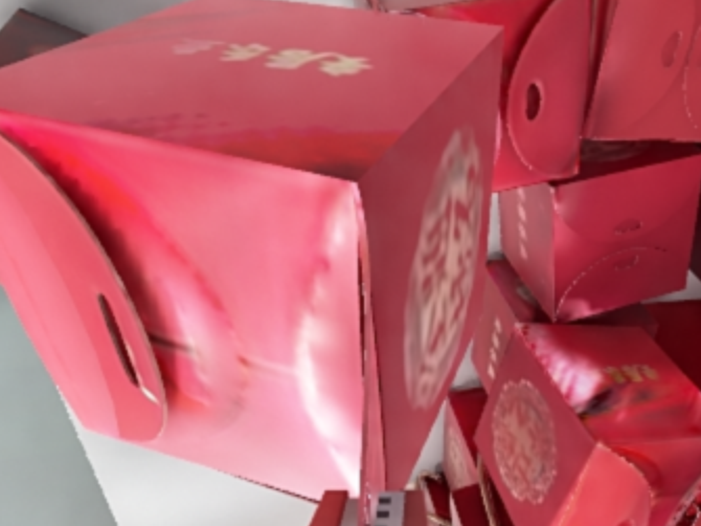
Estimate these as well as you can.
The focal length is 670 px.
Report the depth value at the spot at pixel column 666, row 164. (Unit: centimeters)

33.0 centimeters.

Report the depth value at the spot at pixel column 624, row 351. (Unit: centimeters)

35.8 centimeters.

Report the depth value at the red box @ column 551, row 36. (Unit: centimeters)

28.2 centimeters.

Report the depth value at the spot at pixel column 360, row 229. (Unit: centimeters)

9.5 centimeters.

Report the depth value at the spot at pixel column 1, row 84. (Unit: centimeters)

14.3 centimeters.

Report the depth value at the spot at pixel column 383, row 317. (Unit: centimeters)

12.4 centimeters.

